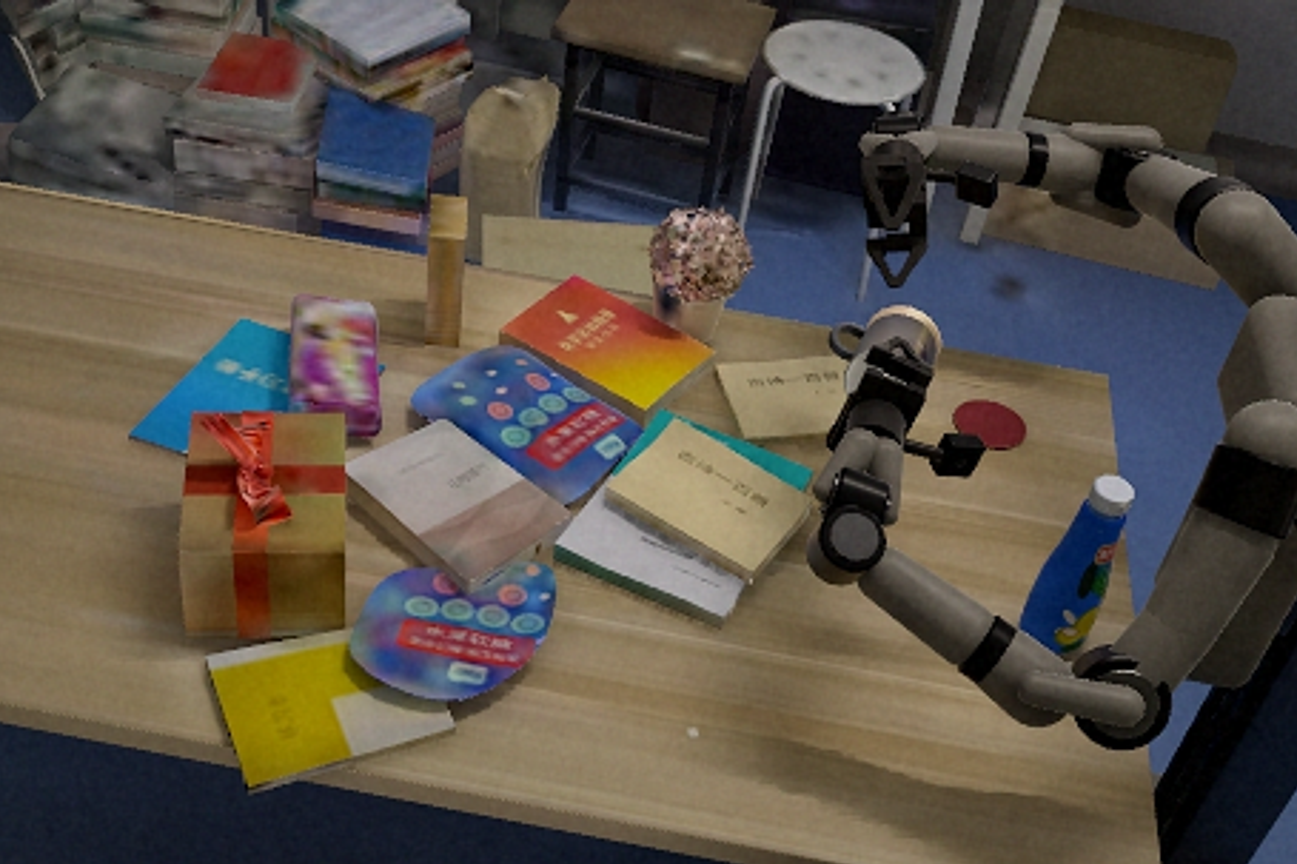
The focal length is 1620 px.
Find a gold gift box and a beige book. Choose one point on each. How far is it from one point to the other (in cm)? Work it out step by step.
Gold gift box: at (289, 583), depth ≈ 157.6 cm
Beige book: at (742, 517), depth ≈ 178.1 cm
Difference across the image ≈ 45.5 cm
Depth difference = 178.1 - 157.6 = 20.5 cm
Distance = √(difference across the image² + depth difference²) = √(45.5² + 20.5²) = 49.9 cm
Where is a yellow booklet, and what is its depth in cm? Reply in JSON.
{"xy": [317, 697], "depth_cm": 156.4}
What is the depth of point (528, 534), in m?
1.74
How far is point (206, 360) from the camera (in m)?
1.91
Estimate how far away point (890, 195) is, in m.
1.77
